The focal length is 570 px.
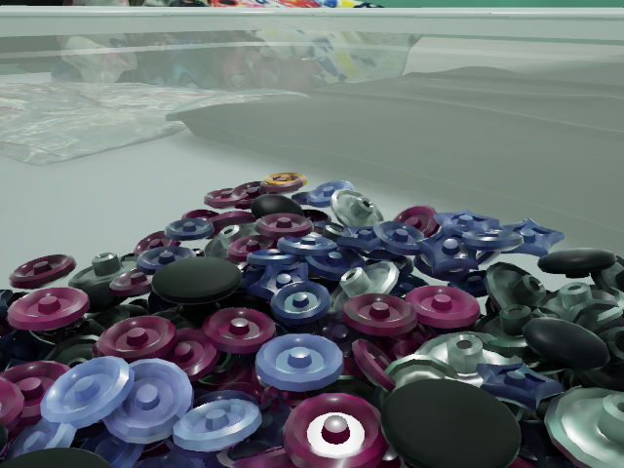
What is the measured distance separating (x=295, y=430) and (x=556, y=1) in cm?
172.6

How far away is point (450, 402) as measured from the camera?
7.0cm

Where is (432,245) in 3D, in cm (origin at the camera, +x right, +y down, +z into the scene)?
(2.5, 0.2, 12.0)

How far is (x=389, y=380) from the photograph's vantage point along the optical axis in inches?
3.53

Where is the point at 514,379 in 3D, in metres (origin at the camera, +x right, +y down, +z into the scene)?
(0.029, 0.021, 0.081)

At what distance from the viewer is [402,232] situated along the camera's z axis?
123mm

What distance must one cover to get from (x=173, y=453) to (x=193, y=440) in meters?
0.020

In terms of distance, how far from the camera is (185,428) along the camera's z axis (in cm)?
7.8

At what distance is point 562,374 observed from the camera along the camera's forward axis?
0.365 feet

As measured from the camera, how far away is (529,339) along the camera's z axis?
0.086m

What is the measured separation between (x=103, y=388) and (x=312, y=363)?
3.1 cm

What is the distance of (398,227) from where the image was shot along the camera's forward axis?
12.7cm

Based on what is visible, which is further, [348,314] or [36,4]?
[36,4]

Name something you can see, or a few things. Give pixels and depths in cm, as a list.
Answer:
- magenta round disc [459, 313]: 10.2 cm

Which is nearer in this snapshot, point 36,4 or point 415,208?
point 415,208

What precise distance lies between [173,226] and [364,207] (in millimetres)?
48

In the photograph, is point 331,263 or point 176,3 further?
point 176,3

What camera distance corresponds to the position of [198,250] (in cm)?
13.6
